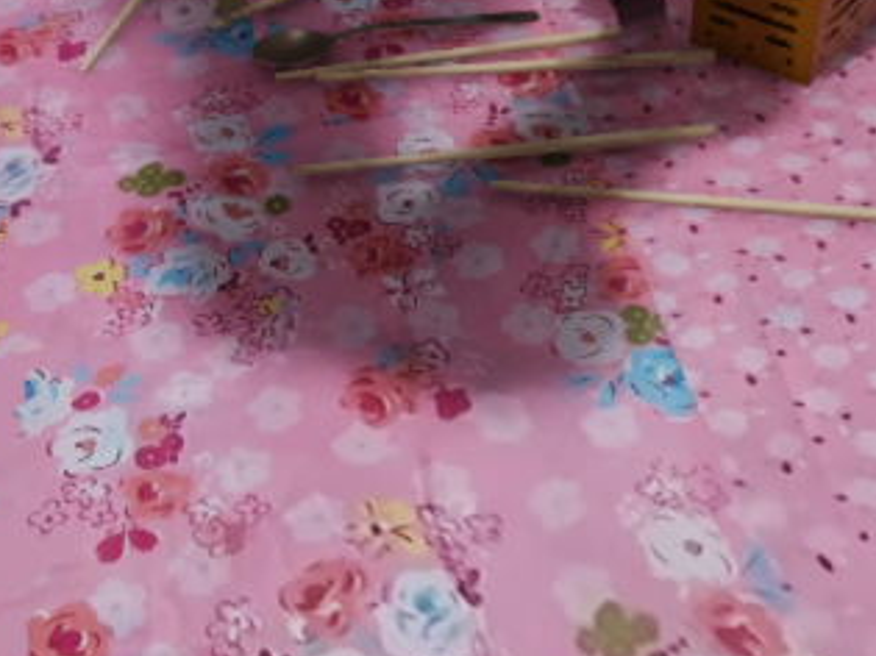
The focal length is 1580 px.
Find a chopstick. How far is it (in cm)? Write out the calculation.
Location: (643, 56)
Edges: (314, 77), (714, 55)
Size in pixels = √((714 - 314)² + (77 - 55)²) = 401 px
Physical size ≈ 22.3 cm
Depth = focal length · physical size / size in pixels = 1580 · 22.3 / 401 = 87.9 cm
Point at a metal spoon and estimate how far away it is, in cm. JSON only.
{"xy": [287, 54], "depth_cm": 89.4}
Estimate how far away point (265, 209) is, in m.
0.796
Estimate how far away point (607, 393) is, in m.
0.700
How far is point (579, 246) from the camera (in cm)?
77.3
